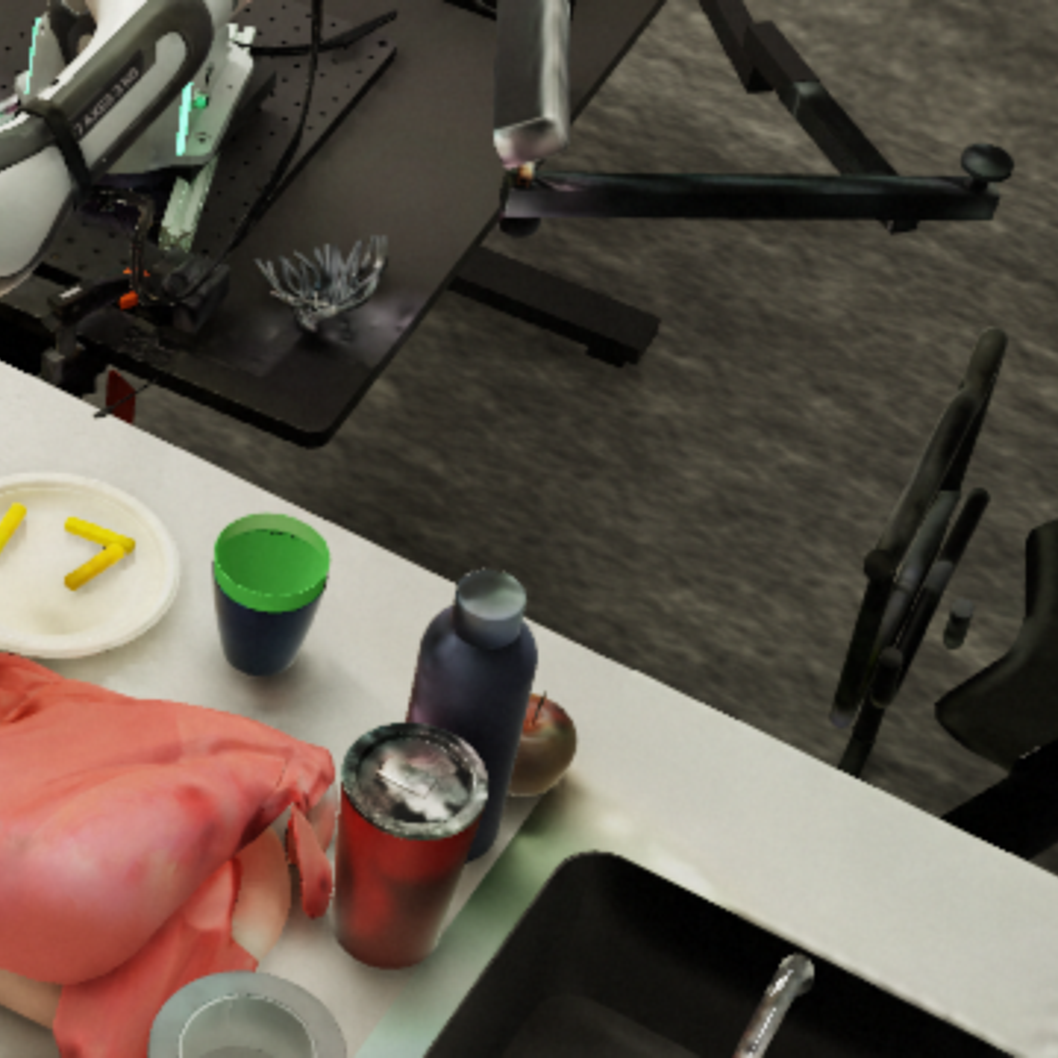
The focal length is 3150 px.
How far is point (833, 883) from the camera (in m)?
2.065
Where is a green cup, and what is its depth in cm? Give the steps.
Location: (257, 562)
Edge pixels: (214, 561), (331, 561)
Size in the image = 331 − 214 = 117 px
Real size ≈ 7.9 cm
Distance from the camera = focal length × real size ÷ size in the image = 3150 × 7.9 ÷ 117 = 212.7 cm
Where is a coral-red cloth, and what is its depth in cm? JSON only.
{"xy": [104, 800], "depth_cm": 190.4}
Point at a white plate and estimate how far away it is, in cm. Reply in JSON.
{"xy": [13, 586], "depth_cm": 218.8}
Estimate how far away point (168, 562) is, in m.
2.194
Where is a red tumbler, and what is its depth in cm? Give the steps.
Location: (415, 853)
Edge pixels: (335, 841), (469, 851)
Size in the image = √((469 − 335)² + (851 − 841)²) = 134 px
Real size ≈ 8.3 cm
Distance from the camera = focal length × real size ÷ size in the image = 3150 × 8.3 ÷ 134 = 195.1 cm
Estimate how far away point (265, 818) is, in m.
1.975
